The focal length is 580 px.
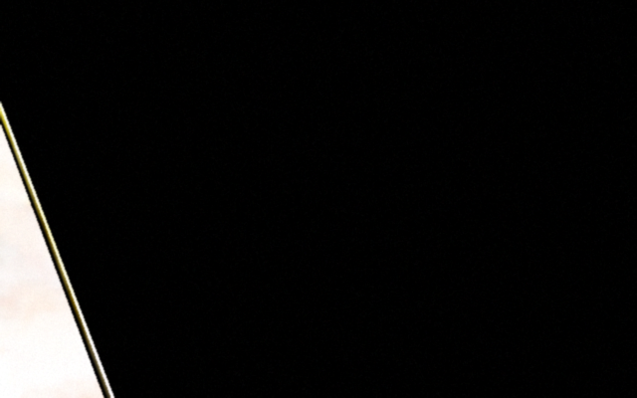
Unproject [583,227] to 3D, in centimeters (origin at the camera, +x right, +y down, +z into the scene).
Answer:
(7.5, 0.8, 16.4)

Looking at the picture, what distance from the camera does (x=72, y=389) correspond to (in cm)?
151.9

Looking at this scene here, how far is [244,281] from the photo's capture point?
0.408 m

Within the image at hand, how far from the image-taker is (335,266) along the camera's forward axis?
0.291 metres

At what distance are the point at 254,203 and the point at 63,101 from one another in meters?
0.581

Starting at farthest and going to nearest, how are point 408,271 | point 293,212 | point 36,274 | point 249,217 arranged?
point 36,274
point 249,217
point 293,212
point 408,271

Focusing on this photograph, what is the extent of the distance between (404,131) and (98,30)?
16.97 inches

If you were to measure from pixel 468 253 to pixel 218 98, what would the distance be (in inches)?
8.03

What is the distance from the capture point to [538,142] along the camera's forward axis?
0.169 meters

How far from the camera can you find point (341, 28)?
232mm

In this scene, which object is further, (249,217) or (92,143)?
(92,143)

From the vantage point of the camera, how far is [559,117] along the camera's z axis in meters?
0.161

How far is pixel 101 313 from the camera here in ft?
3.715

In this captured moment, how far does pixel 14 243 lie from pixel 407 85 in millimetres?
1741

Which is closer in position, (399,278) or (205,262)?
(399,278)

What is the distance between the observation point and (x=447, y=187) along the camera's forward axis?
0.678ft

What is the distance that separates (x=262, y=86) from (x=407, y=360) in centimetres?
15.4

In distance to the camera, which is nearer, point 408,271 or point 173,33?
point 408,271

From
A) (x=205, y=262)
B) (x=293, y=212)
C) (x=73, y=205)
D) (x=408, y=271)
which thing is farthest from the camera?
(x=73, y=205)

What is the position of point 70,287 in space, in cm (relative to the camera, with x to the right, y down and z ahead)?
(-63.0, 22.3, 147.6)

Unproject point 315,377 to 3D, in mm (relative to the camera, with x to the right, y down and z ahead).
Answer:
(-2, 108, 352)

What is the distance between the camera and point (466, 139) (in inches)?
7.58

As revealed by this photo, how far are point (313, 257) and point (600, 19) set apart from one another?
0.643ft
